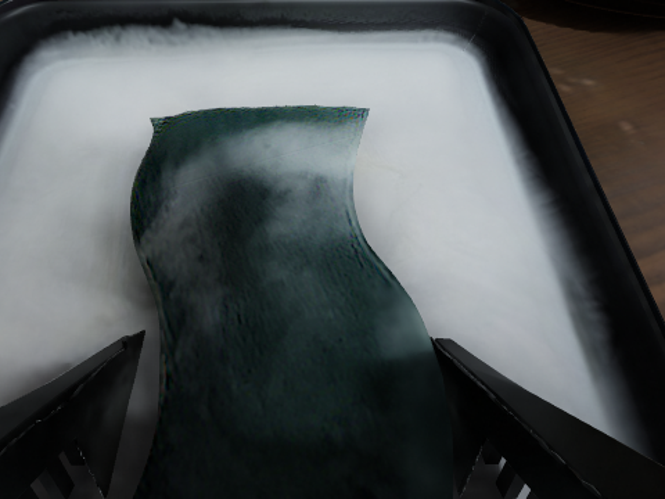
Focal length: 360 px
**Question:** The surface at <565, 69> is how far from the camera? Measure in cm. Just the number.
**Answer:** 18.7

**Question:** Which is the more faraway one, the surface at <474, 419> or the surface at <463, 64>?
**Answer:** surface at <463, 64>

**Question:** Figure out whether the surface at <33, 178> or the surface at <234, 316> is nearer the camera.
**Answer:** surface at <234, 316>

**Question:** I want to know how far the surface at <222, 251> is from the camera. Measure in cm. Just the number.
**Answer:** 9.0

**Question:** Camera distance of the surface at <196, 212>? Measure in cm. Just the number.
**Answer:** 9.4

